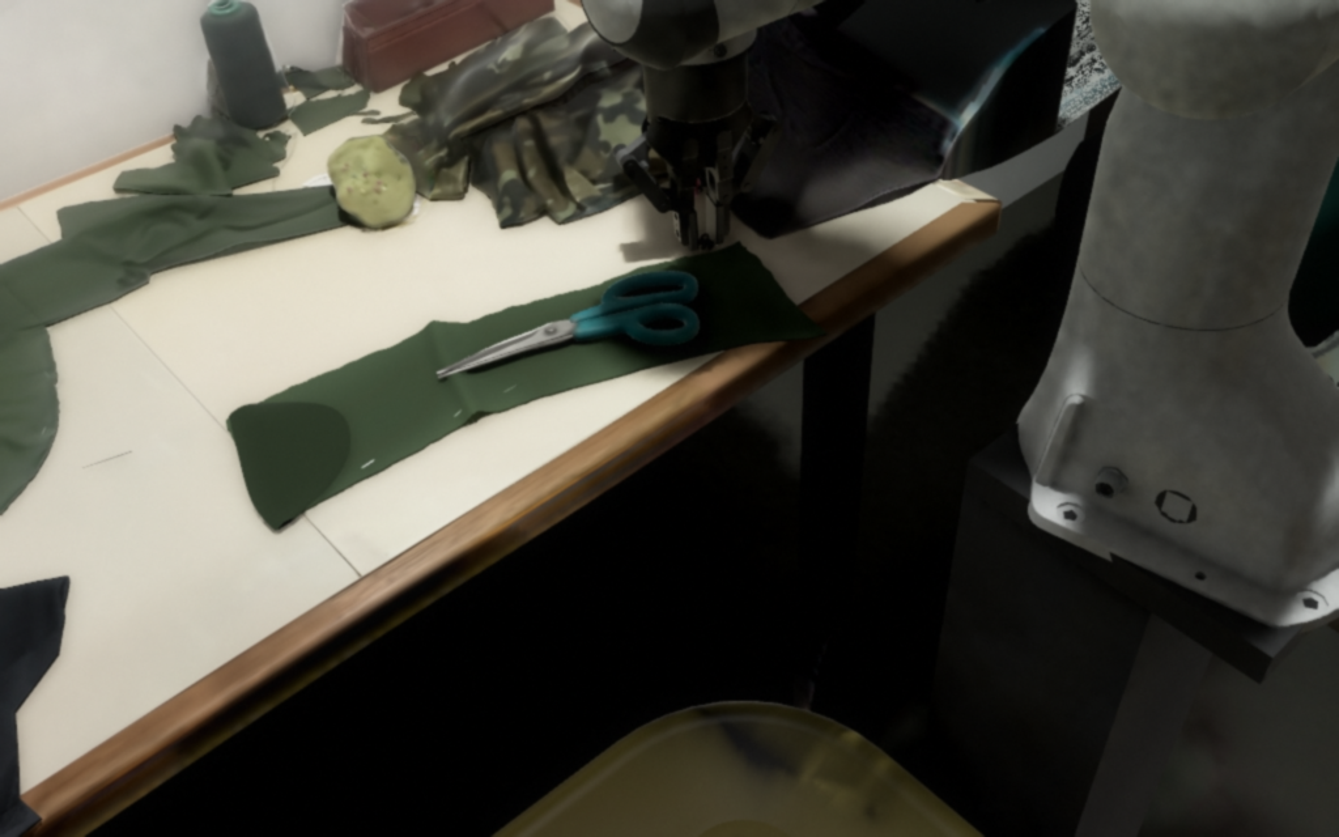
If you measured straight from the dark green fabric scrap at <236, 149> to the dark thread cone at <249, 77> with a ruler, what would you get? Use m.
Answer: 0.069
Find the true width of the yellow green pin cushion. Use m.
Answer: 0.066
Looking at this photo, what's the depth of the blue handled scissors? Use m.
Answer: 0.900
